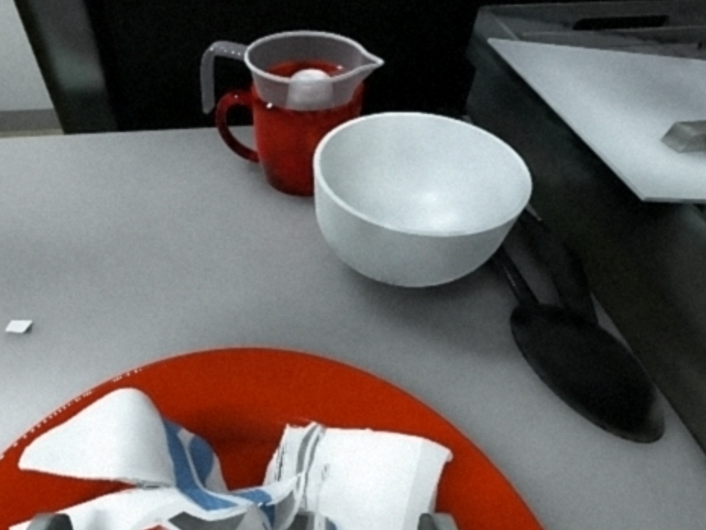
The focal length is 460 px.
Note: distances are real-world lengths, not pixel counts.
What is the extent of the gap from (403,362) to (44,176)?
1.105 ft

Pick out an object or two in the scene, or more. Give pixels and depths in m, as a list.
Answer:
- small white bowl (421, 217): 0.362 m
- black turner (557, 258): 0.331 m

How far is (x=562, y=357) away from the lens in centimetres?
28.0

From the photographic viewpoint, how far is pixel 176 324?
0.277 meters

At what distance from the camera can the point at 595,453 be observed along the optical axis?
0.256 m

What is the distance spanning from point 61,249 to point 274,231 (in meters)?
0.158

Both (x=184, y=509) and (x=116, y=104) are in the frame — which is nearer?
(x=184, y=509)

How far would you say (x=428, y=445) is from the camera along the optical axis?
0.159 meters

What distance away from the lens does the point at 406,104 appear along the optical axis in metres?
0.551

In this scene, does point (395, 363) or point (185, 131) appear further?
point (185, 131)

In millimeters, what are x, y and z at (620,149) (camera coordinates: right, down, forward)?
(145, -61, 300)

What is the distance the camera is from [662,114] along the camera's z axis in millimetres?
354

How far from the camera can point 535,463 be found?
0.809 ft

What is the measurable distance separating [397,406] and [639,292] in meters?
0.175

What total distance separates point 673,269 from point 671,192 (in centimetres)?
4.1

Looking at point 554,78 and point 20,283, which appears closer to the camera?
point 20,283

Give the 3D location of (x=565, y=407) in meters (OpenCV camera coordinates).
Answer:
(0.114, 0.083, 0.274)

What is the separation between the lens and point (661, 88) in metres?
0.392
